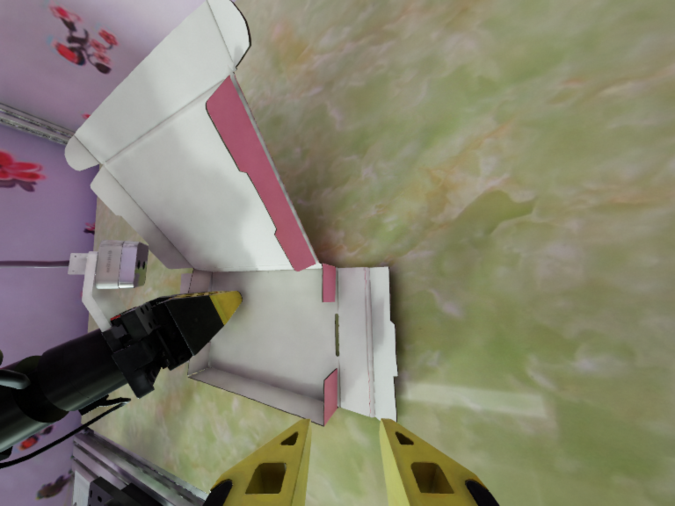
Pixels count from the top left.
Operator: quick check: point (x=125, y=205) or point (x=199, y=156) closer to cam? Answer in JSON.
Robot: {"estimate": "point (x=199, y=156)"}
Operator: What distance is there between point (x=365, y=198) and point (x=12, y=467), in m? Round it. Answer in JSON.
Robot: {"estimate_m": 0.86}
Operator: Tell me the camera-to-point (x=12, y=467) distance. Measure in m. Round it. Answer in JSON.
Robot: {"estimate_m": 0.40}
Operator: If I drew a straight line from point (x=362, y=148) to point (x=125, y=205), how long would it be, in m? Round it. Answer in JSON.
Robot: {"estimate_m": 0.25}
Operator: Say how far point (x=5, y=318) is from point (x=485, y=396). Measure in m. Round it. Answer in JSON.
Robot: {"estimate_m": 0.85}
